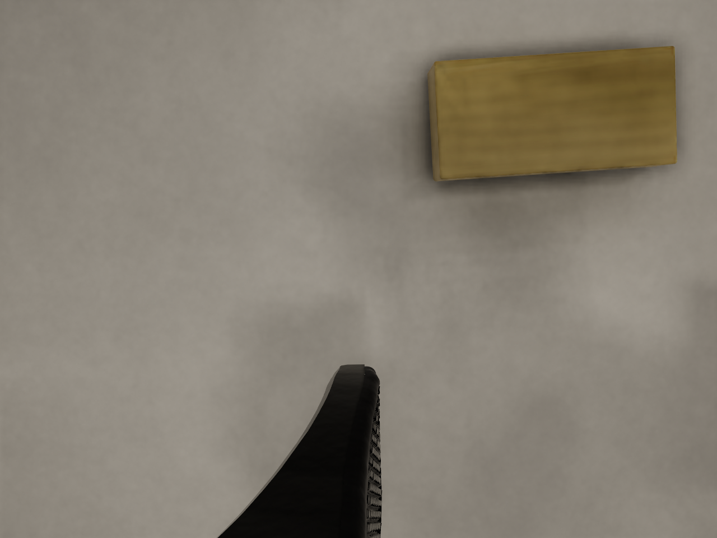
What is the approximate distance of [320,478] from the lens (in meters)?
0.075

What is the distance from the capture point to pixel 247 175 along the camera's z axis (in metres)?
0.172

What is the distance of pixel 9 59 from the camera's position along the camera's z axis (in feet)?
0.552

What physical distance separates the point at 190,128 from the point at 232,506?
0.103m

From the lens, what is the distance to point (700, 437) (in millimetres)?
182

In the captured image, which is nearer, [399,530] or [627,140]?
[627,140]

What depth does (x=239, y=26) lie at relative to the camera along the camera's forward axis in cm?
16.9

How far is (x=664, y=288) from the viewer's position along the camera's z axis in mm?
178

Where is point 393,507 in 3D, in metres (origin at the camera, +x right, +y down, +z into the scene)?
(0.010, 0.066, 0.182)

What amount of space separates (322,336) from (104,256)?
0.061m

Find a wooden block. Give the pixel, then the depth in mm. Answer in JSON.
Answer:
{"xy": [569, 123], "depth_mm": 159}

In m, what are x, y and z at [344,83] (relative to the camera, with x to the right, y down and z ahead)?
(-0.004, -0.048, 0.171)

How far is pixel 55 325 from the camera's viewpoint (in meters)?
0.175

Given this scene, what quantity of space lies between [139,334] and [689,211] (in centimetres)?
15.1

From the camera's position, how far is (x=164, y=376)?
0.581 feet

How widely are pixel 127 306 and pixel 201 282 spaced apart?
21 millimetres
